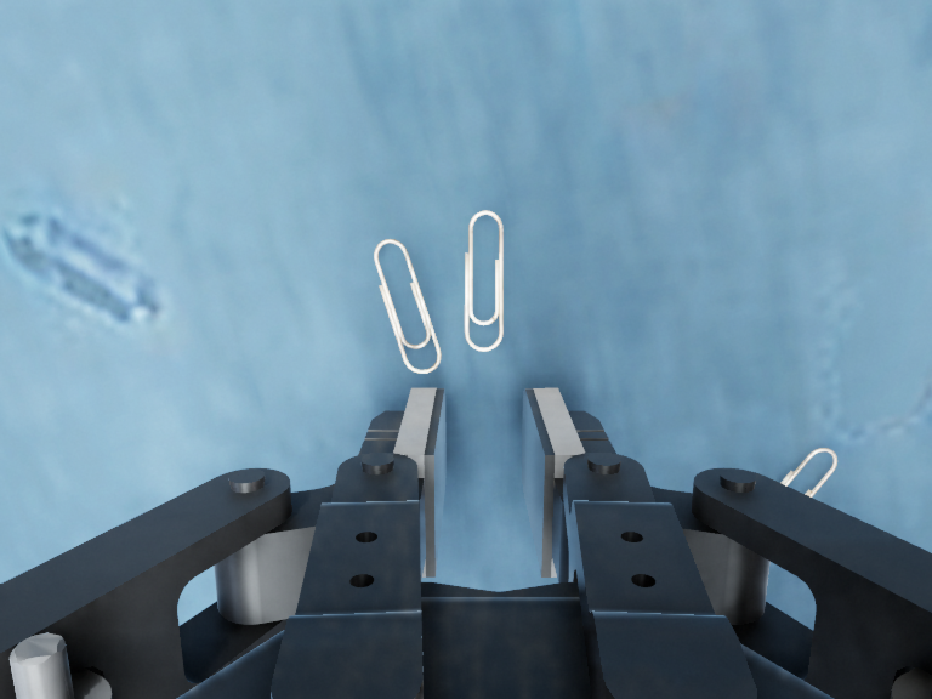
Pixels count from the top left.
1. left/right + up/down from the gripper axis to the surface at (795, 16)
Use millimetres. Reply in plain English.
Shift it 56 mm to the right and 80 mm up.
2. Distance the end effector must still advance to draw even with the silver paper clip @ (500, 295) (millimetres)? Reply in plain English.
It's 7 mm.
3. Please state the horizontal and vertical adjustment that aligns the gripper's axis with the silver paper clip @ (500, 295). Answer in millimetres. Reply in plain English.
The sideways and vertical offset from the gripper's axis to the silver paper clip @ (500, 295) is 3 mm to the right and 29 mm up.
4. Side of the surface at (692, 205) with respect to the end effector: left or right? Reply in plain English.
From what I can see, right.
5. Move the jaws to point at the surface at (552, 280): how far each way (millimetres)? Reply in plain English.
13 mm to the right and 32 mm up.
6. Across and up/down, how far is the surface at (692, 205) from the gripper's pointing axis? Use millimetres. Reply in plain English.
To line the gripper up with the surface at (692, 205) in its own frame, it should move 40 mm to the right and 46 mm up.
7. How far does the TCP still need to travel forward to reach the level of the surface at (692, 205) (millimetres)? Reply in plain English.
Roughly 8 mm ahead of the tips.
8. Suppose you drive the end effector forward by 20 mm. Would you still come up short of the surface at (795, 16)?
No.
